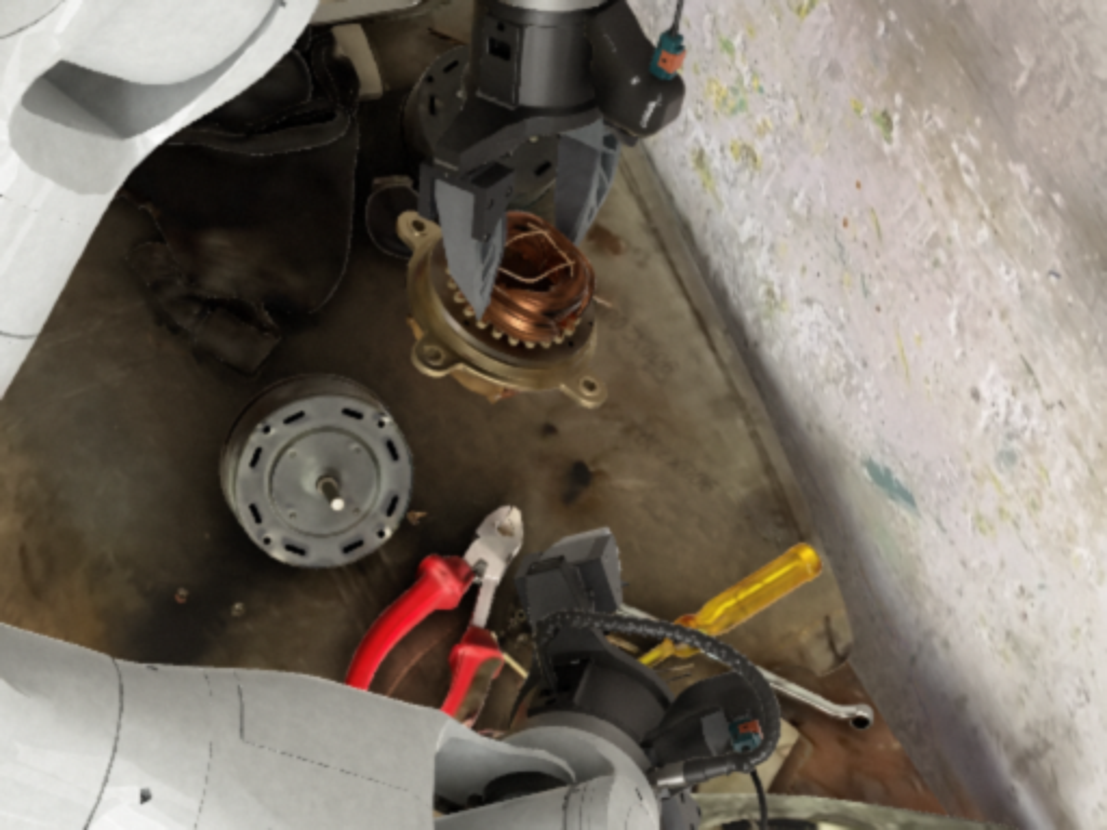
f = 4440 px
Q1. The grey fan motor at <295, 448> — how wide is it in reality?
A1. 0.09 meters

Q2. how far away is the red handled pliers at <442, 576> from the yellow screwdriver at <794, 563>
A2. 0.19 meters

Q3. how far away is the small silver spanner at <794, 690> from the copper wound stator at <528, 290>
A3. 0.25 meters

